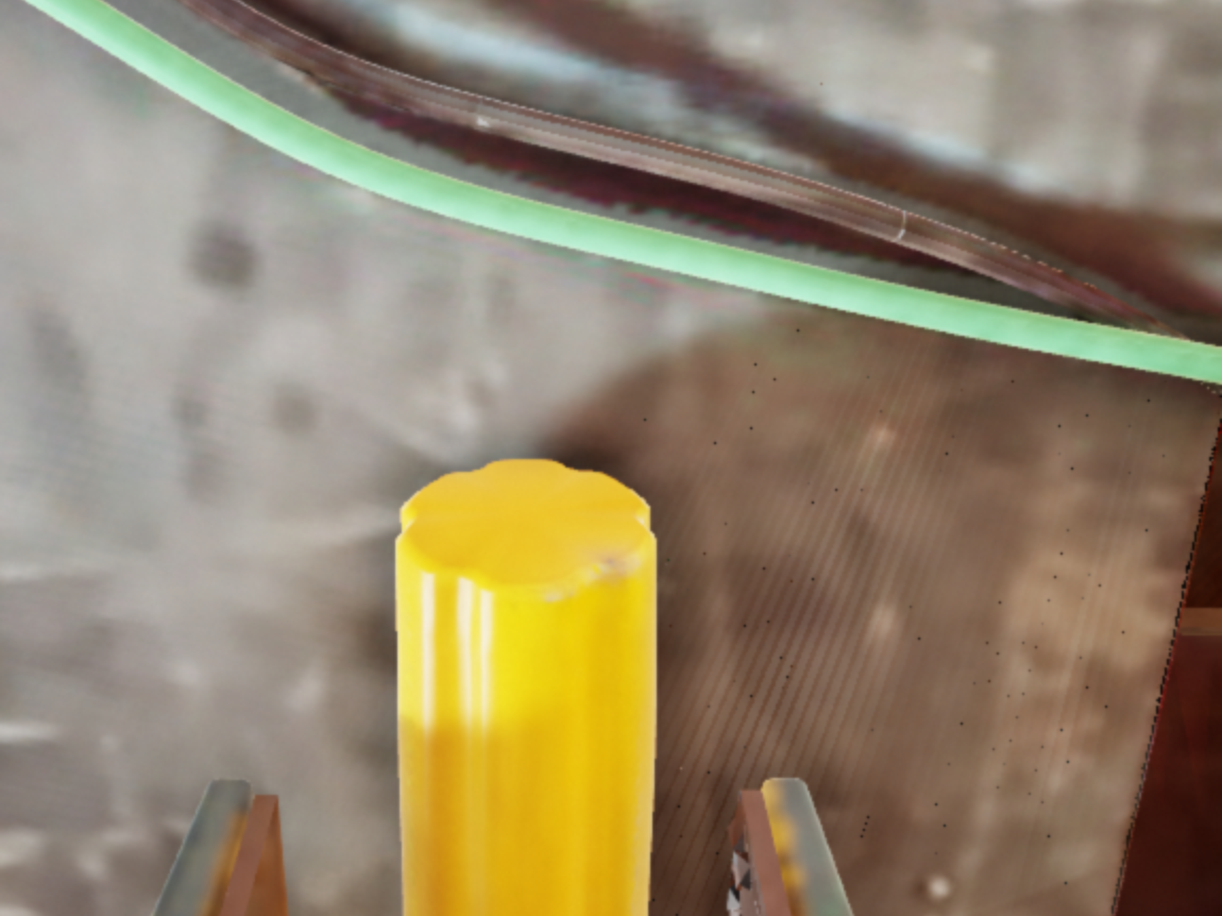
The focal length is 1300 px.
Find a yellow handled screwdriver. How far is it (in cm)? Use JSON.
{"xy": [532, 908], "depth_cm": 11.3}
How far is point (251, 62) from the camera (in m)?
0.112
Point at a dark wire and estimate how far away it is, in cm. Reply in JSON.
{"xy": [470, 105], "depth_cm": 11.0}
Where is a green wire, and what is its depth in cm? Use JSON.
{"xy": [98, 13], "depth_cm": 10.2}
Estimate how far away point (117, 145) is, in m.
0.114
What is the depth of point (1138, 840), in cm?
24.8
